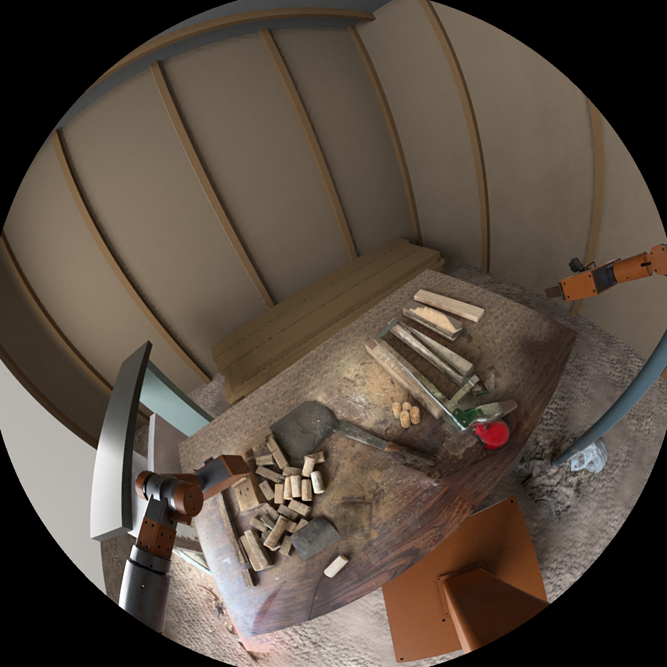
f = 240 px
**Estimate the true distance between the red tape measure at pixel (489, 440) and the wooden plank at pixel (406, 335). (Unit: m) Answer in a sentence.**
The direct distance between the red tape measure at pixel (489, 440) and the wooden plank at pixel (406, 335) works out to 0.359 m.

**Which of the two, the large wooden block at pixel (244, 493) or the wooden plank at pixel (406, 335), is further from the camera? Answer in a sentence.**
Of the large wooden block at pixel (244, 493) and the wooden plank at pixel (406, 335), the one with the larger depth is the wooden plank.

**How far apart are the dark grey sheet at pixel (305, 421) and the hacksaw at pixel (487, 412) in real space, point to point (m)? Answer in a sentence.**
The vector from the dark grey sheet at pixel (305, 421) to the hacksaw at pixel (487, 412) has a length of 0.438 m.

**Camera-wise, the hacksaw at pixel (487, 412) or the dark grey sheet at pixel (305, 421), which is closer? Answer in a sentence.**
Comparing the hacksaw at pixel (487, 412) with the dark grey sheet at pixel (305, 421), the nearer to the camera is the hacksaw.

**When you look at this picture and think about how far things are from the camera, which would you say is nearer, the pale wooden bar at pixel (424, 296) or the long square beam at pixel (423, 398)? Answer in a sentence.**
Of the pale wooden bar at pixel (424, 296) and the long square beam at pixel (423, 398), the camera is closer to the long square beam.

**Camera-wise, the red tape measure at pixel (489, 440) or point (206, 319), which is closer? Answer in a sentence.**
Weighing the red tape measure at pixel (489, 440) against point (206, 319) for camera distance, the nearer is the red tape measure at pixel (489, 440).

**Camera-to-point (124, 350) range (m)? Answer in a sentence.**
The camera sees point (124, 350) at a depth of 1.516 m.

